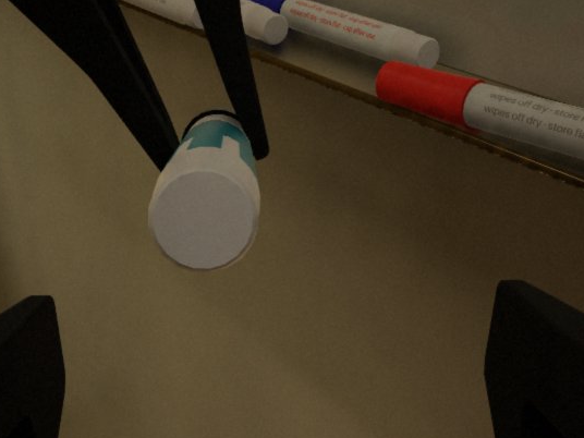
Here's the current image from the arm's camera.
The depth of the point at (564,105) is 28.4 cm.
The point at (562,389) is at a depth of 8.1 cm.
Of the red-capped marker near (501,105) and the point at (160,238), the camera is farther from the red-capped marker near (501,105).
